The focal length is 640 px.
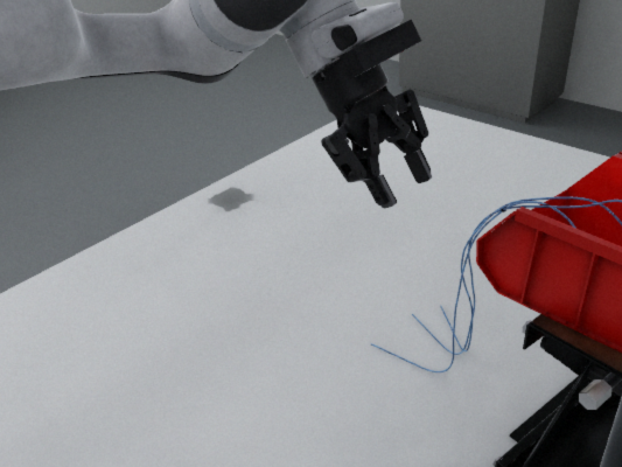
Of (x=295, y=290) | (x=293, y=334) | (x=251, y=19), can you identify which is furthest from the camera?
(x=295, y=290)

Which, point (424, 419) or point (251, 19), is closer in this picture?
point (251, 19)

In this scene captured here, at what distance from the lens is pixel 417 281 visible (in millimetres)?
1349

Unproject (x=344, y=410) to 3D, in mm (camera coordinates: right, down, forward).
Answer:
(57, 299, 1075)

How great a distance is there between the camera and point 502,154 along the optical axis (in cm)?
179.9

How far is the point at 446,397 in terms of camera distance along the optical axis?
1087 mm

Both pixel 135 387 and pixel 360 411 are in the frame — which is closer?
pixel 360 411

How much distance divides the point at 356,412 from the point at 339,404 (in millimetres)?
34

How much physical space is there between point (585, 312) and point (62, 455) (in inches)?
32.33

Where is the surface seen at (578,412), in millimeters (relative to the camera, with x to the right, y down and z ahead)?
(433, 290, 1040)

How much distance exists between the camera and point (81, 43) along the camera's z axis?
55.6cm

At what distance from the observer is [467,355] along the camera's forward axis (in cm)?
116.5

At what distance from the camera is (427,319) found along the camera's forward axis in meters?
1.251

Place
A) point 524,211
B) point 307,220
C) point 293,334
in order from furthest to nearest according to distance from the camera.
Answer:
point 307,220 > point 293,334 > point 524,211

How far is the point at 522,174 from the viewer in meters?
1.700

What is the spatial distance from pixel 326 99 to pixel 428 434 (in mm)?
594

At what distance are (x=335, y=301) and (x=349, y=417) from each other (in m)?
0.299

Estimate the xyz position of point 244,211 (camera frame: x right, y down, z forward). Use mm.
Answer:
(-170, -55, 1621)

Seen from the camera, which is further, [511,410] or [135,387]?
[135,387]

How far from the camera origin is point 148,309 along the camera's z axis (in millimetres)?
1319

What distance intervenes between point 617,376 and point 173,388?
2.392ft

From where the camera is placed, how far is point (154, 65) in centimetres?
67.6

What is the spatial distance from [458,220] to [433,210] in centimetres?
6.9
